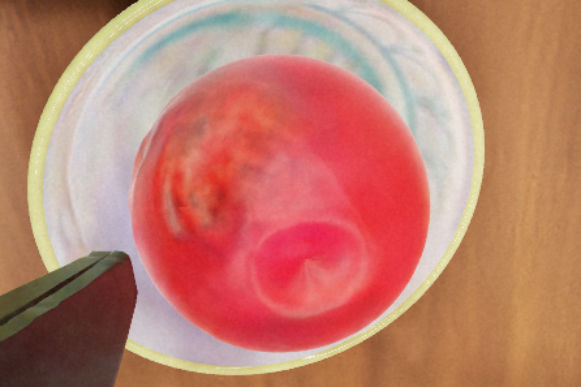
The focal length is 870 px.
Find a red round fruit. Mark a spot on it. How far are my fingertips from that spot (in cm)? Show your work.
Where the fingertips would meet: pixel (361, 254), depth ≈ 14.4 cm
Red round fruit: pixel (304, 186), depth ≈ 19.4 cm
Forward = object depth - fingertip depth = 19.4 - 14.4 = 5.0 cm
Right of the fingertips ≈ -1.4 cm
Down from the fingertips ≈ -1.3 cm
Total distance = √(forward² + right² + down²) = √(5.0² + (-1.4)² + (-1.3)²) = 5.4 cm
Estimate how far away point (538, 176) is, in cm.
29.7
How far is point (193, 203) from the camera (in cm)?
19.6
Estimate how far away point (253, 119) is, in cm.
19.8
